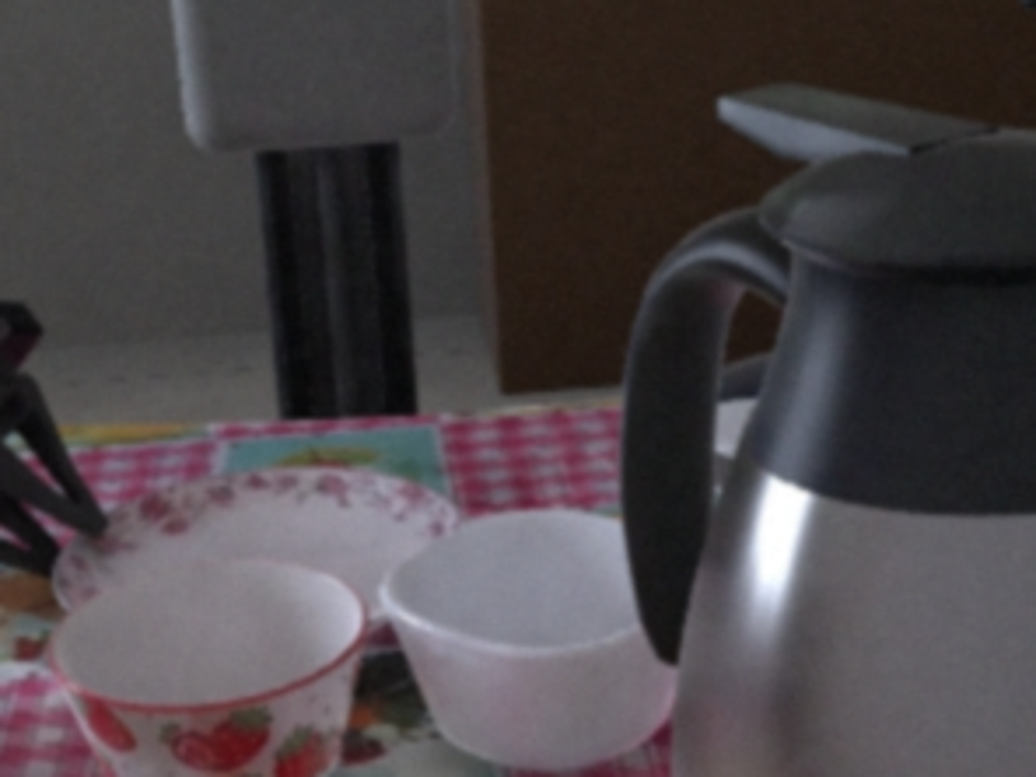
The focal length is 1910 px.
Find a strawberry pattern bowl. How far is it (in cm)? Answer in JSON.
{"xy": [201, 673], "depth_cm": 73.5}
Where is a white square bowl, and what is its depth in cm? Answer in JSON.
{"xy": [519, 593], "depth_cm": 75.6}
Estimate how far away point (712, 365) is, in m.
0.50
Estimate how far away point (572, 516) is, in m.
0.75
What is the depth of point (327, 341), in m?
1.36
